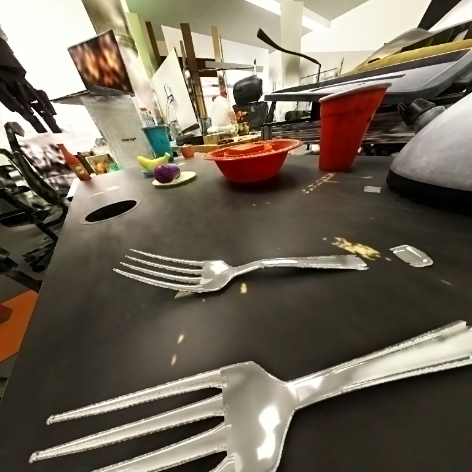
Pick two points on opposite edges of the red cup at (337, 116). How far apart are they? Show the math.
True span ~ 7.3 cm
Endpoints: (320, 107), (366, 131)
Span in pixels = sqrt((366 - 320)**2 + (131 - 107)**2) = 52 px
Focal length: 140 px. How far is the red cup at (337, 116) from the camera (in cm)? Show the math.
Depth = focal length * true span / span in pixels = 140 * 7.3 / 52 = 19.7 cm
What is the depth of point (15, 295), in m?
1.124
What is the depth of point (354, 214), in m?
0.135
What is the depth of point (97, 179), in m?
0.481
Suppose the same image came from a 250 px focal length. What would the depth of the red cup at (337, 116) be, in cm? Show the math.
Depth = focal length * true span / span in pixels = 250 * 7.3 / 52 = 35.1 cm
